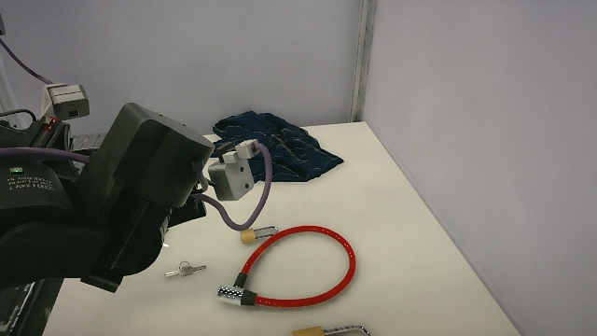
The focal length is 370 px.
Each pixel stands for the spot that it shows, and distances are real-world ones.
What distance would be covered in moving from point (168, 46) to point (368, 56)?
538mm

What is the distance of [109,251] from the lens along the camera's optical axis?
0.884 ft

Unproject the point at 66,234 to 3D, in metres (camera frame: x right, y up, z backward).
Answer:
(-0.141, -0.040, -0.223)

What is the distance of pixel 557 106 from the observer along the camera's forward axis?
1.485ft

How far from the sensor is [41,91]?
0.941 metres

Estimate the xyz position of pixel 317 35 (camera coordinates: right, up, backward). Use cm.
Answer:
(5.2, 35.6, -99.3)

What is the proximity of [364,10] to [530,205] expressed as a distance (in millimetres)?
651

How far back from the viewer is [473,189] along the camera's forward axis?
0.633m

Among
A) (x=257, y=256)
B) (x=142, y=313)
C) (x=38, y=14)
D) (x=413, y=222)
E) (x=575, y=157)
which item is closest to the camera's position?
(x=575, y=157)

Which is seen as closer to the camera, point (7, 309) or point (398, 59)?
point (7, 309)

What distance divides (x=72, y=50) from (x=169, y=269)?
2.041 feet

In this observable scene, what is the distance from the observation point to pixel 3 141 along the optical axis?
42.0 centimetres

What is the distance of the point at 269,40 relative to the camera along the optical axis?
3.202 ft

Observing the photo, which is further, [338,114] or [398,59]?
[338,114]

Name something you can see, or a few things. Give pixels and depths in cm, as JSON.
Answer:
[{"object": "red cable lock", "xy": [244, 297], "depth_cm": 57.7}, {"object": "silver keys", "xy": [184, 272], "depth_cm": 64.2}, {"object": "large brass padlock", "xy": [303, 332], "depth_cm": 53.8}, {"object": "small brass padlock", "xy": [247, 234], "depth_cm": 70.0}]

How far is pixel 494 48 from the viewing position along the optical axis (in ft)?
1.796

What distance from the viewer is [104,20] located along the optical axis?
0.877m

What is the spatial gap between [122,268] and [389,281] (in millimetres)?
474
